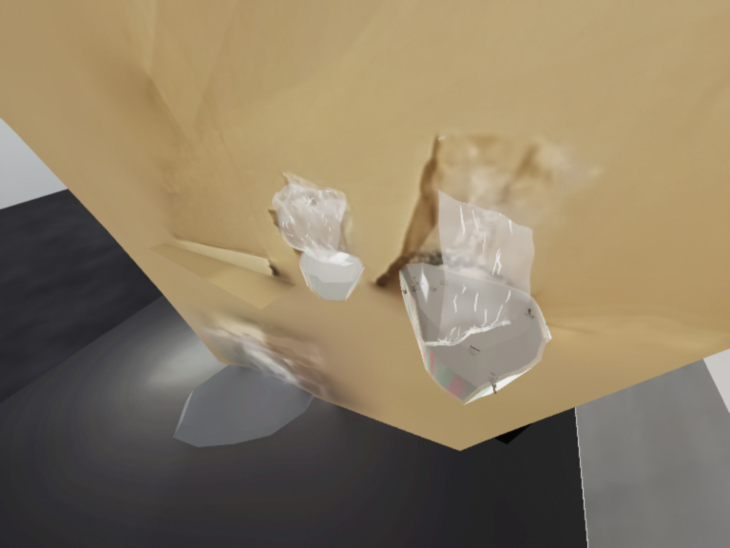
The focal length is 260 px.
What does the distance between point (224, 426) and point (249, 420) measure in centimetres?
6.5

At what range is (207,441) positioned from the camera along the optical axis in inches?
28.98

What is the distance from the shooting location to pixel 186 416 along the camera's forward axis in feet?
2.474

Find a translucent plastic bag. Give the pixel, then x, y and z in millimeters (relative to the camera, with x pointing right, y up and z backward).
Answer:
(242, 405), at (-355, -383, -769)

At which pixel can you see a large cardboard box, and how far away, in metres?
(253, 283), 0.401 metres

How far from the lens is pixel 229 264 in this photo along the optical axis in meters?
0.437

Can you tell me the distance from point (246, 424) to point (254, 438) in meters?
0.047

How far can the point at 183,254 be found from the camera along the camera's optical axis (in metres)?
0.445

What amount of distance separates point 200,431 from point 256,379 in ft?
0.605

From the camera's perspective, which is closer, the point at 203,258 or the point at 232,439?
the point at 203,258

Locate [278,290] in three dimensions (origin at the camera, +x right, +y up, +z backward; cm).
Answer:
(-12.8, -2.5, -39.3)

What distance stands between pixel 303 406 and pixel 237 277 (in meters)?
0.559

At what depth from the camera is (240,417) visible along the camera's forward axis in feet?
2.473

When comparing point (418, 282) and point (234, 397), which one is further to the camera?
point (234, 397)

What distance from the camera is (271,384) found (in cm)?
80.9

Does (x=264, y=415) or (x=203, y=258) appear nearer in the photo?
(x=203, y=258)

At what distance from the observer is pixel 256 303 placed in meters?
0.362

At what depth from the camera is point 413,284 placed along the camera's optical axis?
260 millimetres

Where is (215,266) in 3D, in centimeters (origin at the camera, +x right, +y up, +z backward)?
(-24.1, 1.1, -42.5)
